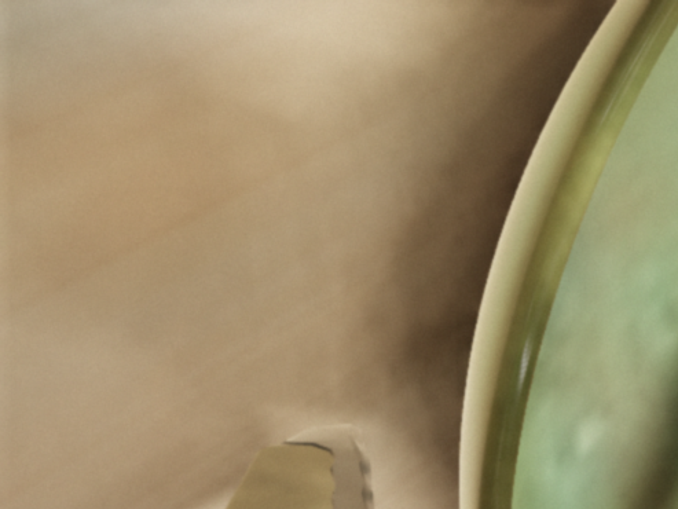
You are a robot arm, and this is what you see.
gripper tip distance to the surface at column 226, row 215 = 0.06 meters
